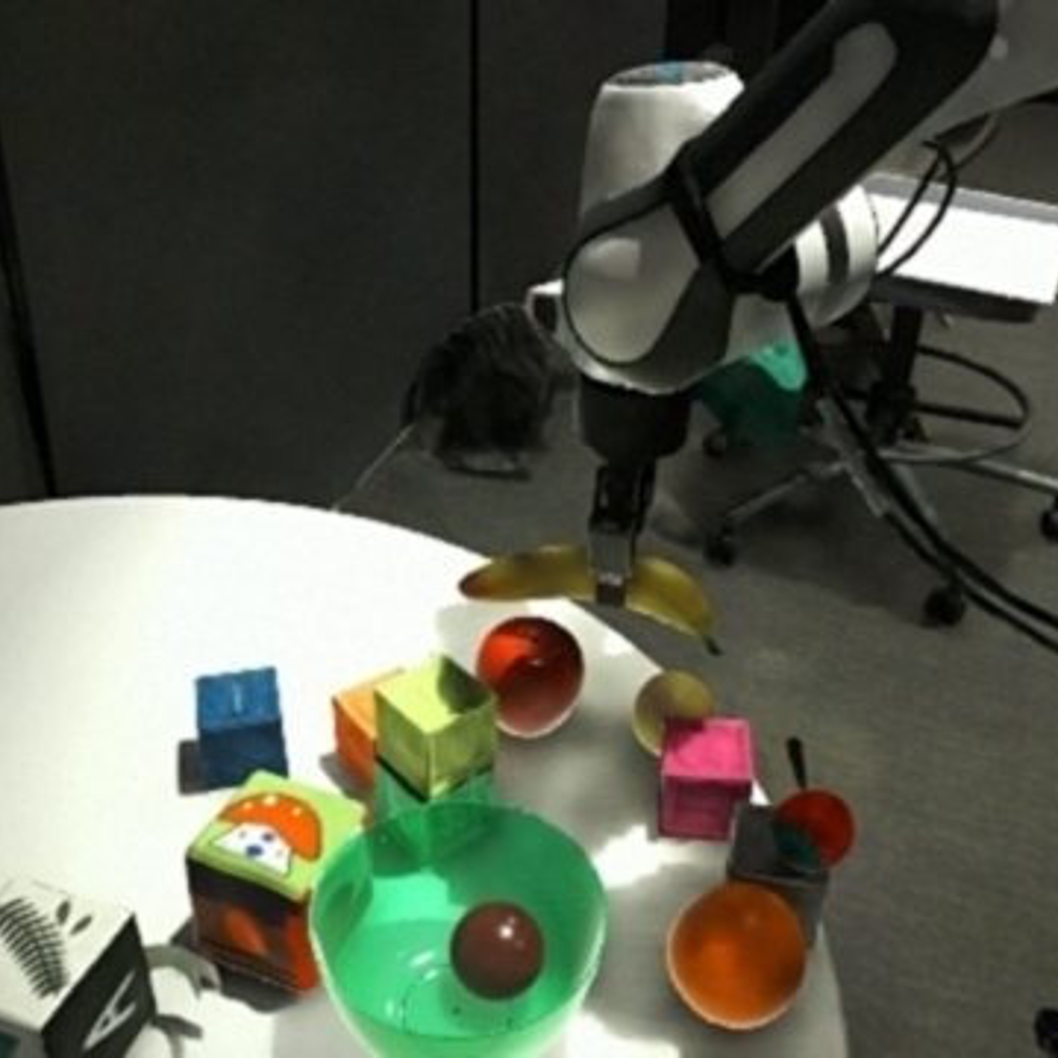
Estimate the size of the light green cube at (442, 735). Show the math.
Actual size ≈ 7.2 cm
Endpoints: (410, 670), (464, 778)
Size in pixels = sqrt((464 - 410)^2 + (778 - 670)^2) = 121 px
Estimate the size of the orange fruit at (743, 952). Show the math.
Actual size ≈ 7.2 cm
Endpoints: (676, 986), (798, 925)
Size in pixels = sqrt((798 - 676)^2 + (986 - 925)^2) = 136 px
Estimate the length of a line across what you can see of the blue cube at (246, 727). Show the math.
Actual size ≈ 5.2 cm
Endpoints: (200, 734), (281, 723)
Size in pixels = sqrt((281 - 200)^2 + (734 - 723)^2) = 82 px
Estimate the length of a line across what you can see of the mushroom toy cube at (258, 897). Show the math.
Actual size ≈ 10.6 cm
Endpoints: (237, 969), (294, 782)
Size in pixels = sqrt((294 - 237)^2 + (969 - 782)^2) = 195 px
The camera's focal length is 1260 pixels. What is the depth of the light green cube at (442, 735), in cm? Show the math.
Distance from the camera = focal length * actual size / size in pixels = 1260 * 7.2 / 121 = 75.0 cm
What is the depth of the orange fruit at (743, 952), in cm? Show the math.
Distance from the camera = focal length * actual size / size in pixels = 1260 * 7.2 / 136 = 66.7 cm
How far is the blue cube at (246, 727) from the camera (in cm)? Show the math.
Distance from the camera = focal length * actual size / size in pixels = 1260 * 5.2 / 82 = 79.9 cm
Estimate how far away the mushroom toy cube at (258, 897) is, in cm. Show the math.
Distance from the camera = focal length * actual size / size in pixels = 1260 * 10.6 / 195 = 68.5 cm
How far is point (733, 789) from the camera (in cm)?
77.0
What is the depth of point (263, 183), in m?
1.99
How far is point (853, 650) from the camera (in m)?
2.14
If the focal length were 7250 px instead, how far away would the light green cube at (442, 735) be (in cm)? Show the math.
Distance from the camera = focal length * actual size / size in pixels = 7250 * 7.2 / 121 = 431.4 cm
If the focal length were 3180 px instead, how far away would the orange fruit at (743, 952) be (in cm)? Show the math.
Distance from the camera = focal length * actual size / size in pixels = 3180 * 7.2 / 136 = 168.4 cm
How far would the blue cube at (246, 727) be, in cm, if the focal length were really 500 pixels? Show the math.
Distance from the camera = focal length * actual size / size in pixels = 500 * 5.2 / 82 = 31.7 cm
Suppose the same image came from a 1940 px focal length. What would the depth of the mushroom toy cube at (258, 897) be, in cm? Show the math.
Distance from the camera = focal length * actual size / size in pixels = 1940 * 10.6 / 195 = 105.5 cm
